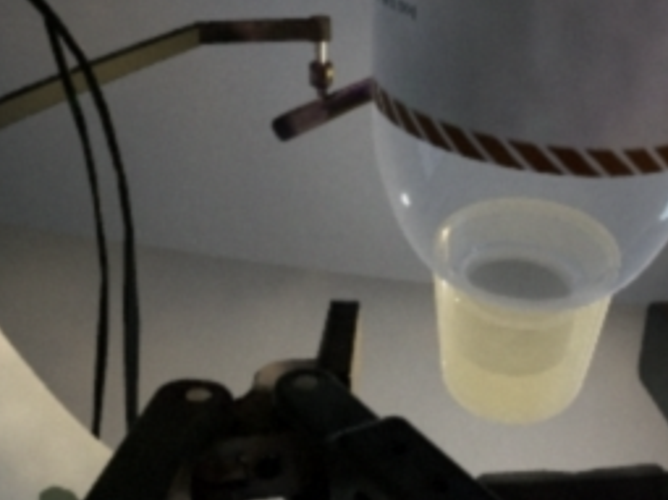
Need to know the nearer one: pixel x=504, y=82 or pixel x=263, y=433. pixel x=504, y=82
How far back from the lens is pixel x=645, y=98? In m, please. approx. 0.081 metres
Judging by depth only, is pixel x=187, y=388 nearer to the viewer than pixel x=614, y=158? no
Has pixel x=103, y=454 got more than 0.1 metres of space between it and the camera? yes
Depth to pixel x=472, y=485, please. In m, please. approx. 0.081 metres
